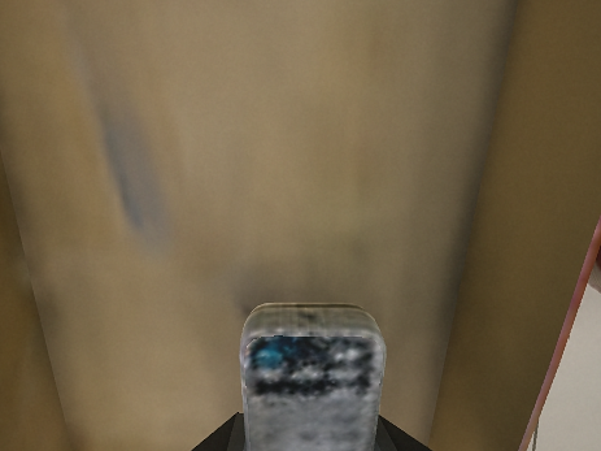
Measure how far the white rounded rectangular box @ (291, 385) and point (487, 59) are from each other.
Answer:
0.147m
Could you check which is nearer to the camera, the white rounded rectangular box @ (291, 385) or point (417, 247)?
Answer:
the white rounded rectangular box @ (291, 385)
I want to know how far point (418, 261) is from the camera.
Answer:
0.173m
In the actual world, point (349, 312) is how far from point (438, 312)?
Answer:
0.081m
